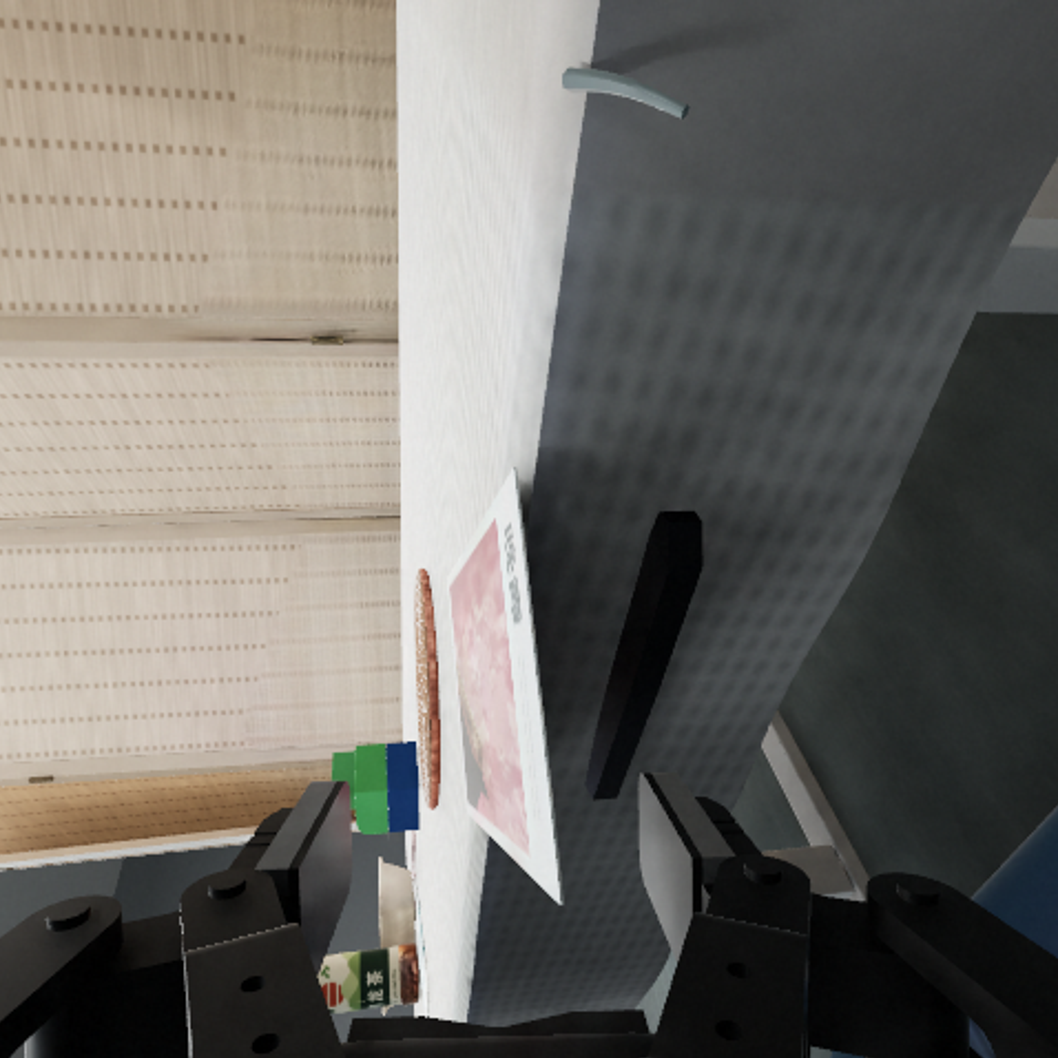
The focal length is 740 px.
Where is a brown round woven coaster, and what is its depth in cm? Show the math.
Pixel: (426, 625)
Edges: (423, 569), (432, 809)
Size in the image = √((432 − 423)² + (809 − 569)²) = 240 px
Actual size ≈ 14.8 cm
Depth = focal length × actual size / size in the image = 740 × 14.8 / 240 = 45.6 cm
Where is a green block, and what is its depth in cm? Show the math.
Pixel: (370, 775)
Edges: (359, 746), (359, 830)
Size in the image = 830 − 746 = 84 px
Actual size ≈ 8.1 cm
Depth = focal length × actual size / size in the image = 740 × 8.1 / 84 = 71.4 cm
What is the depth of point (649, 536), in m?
0.195
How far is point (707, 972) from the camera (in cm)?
7.5
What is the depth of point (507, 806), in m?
0.200
